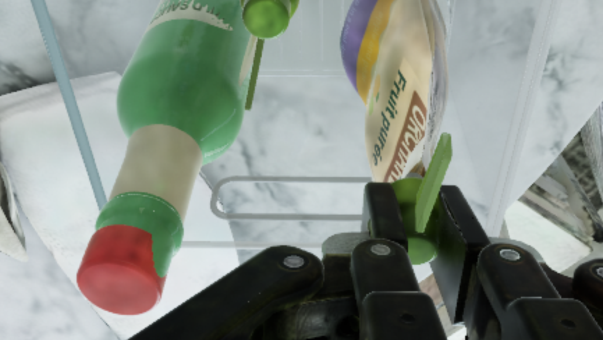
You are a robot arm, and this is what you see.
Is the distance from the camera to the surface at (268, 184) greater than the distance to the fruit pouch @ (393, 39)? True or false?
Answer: true
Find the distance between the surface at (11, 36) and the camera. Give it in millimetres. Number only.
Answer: 328
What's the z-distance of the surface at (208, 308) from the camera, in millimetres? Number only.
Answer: 104
